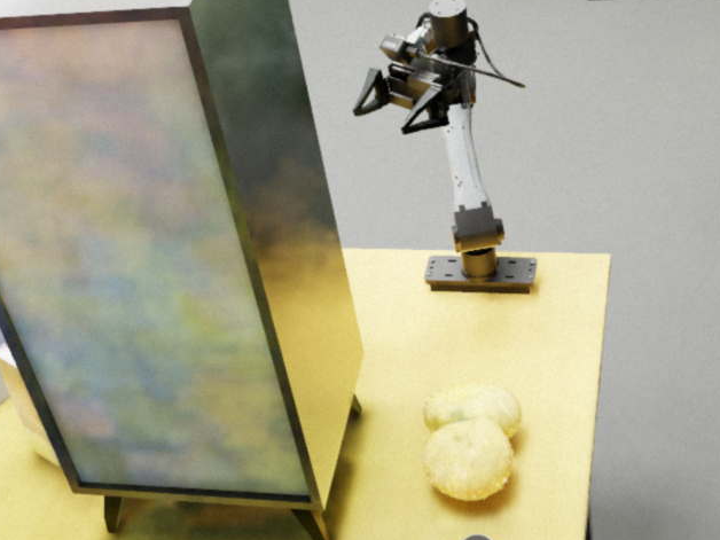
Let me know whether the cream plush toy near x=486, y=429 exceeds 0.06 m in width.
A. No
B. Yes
B. Yes
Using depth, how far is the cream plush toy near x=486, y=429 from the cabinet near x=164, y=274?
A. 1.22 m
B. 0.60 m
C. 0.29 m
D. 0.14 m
B. 0.60 m
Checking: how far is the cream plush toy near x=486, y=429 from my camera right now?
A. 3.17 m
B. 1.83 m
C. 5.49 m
B. 1.83 m
